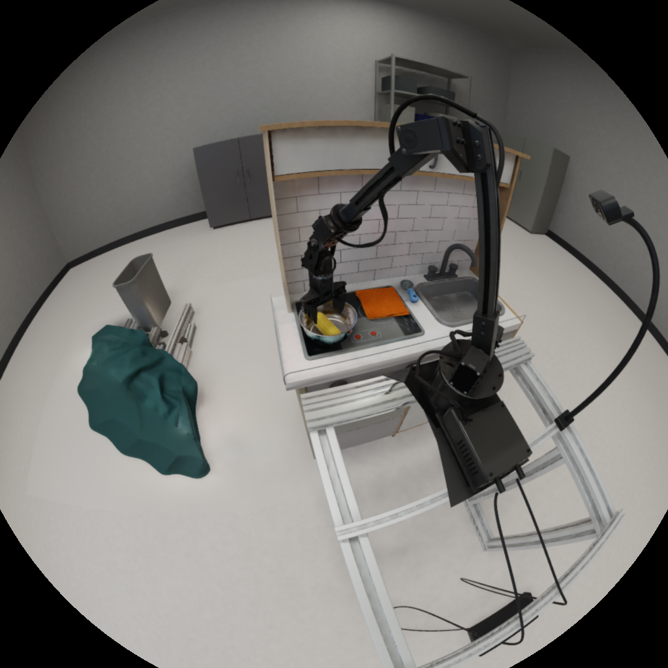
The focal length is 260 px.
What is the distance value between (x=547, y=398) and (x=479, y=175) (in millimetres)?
461

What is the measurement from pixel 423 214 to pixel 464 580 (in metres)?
1.152

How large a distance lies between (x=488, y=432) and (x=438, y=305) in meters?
0.496

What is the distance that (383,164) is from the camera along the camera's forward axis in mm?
424

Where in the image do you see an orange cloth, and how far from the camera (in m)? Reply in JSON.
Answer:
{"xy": [378, 297], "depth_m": 0.644}

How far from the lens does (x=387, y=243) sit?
0.636m

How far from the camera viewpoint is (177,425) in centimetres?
81.8

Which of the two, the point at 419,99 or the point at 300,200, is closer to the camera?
the point at 419,99

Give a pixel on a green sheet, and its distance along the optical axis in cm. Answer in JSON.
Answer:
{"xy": [149, 425], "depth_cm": 80.9}

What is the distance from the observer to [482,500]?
1.994 feet

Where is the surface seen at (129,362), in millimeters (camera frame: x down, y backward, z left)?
(142, -1014, 1022)

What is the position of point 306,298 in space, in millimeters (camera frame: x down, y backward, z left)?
(-66, -476, 50)

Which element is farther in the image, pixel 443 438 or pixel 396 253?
pixel 396 253

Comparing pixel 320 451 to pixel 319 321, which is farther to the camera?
pixel 319 321

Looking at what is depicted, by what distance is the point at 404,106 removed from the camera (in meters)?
0.190

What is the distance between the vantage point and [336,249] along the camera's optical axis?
61.4 centimetres

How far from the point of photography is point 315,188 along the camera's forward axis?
491mm

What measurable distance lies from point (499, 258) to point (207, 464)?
1.061m

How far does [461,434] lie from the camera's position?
296mm
